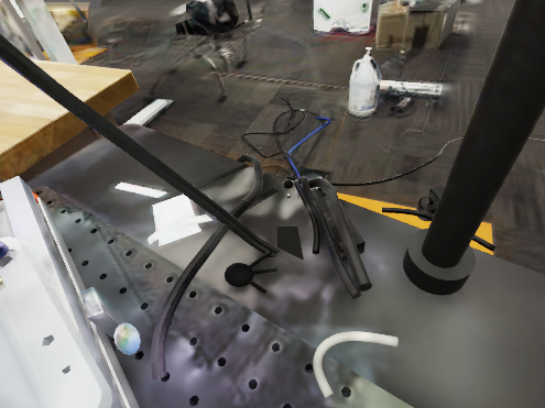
| the surface at (144, 385) or the white jug located at (367, 84) in front | surface at (144, 385) |
| the surface at (476, 319) or the surface at (329, 160) in front | surface at (476, 319) |
| the surface at (216, 122) or the surface at (26, 373) in front | surface at (26, 373) |
